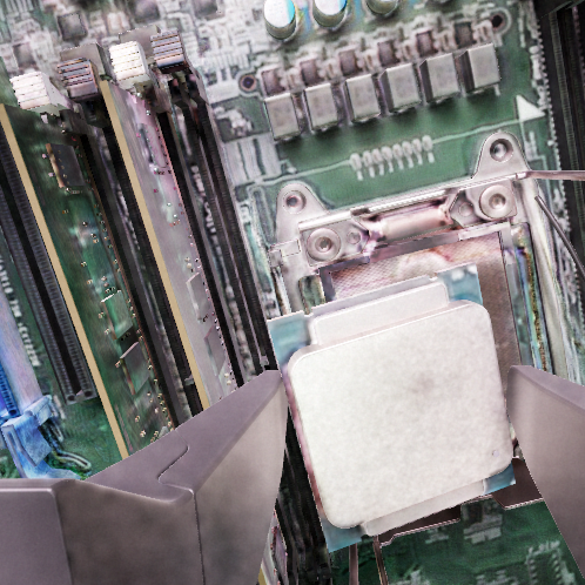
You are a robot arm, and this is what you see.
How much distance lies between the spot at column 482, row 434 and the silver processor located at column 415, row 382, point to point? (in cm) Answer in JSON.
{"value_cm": 2.0}
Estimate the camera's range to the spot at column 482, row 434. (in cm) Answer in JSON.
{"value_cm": 10.3}
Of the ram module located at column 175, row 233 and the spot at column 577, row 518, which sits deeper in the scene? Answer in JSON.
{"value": "ram module located at column 175, row 233"}
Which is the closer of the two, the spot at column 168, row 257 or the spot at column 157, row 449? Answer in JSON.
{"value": "spot at column 157, row 449"}
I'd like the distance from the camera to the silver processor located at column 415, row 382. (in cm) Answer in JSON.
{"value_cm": 9.8}
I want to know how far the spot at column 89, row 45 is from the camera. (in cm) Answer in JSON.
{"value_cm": 12.0}
